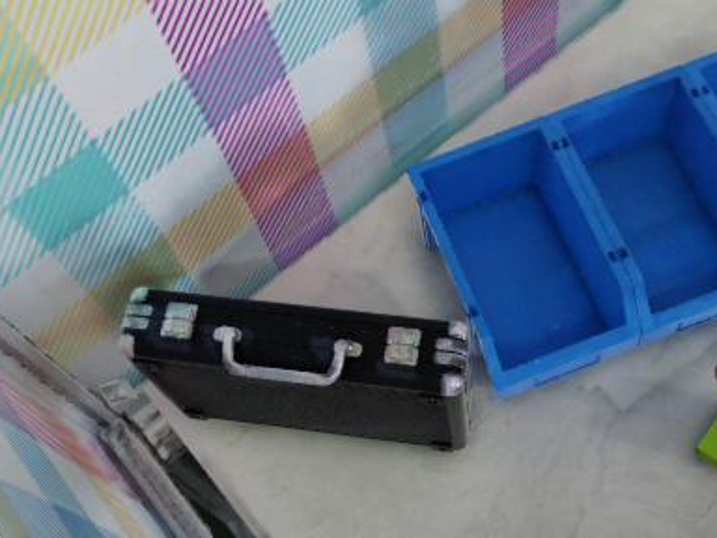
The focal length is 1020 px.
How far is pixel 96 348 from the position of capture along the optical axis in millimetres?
1039

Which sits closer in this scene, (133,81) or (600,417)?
(133,81)

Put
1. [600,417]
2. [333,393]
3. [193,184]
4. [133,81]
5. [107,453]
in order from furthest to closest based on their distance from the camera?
1. [107,453]
2. [600,417]
3. [193,184]
4. [333,393]
5. [133,81]

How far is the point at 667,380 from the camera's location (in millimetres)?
1020

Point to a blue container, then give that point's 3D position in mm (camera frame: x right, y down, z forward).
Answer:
(646, 208), at (312, -66, 1097)

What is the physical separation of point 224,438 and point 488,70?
510 mm

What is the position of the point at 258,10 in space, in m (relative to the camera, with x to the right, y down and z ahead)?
(-0.082, -0.212, 0.838)

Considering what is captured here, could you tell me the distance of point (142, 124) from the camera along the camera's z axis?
0.844m

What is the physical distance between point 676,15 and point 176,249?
64.9 centimetres

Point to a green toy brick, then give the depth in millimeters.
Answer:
(716, 451), 963 millimeters

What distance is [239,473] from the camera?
1.038 meters

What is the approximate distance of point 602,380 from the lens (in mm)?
1029

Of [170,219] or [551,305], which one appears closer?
[170,219]

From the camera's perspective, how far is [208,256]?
1.058 metres

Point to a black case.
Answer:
(312,387)

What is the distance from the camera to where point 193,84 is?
2.791ft

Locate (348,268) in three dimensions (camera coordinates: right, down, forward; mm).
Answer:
(-11, -1, 1116)

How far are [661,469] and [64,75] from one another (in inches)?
25.81

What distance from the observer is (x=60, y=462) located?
83.7 cm

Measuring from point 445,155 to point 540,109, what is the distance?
19.7 centimetres
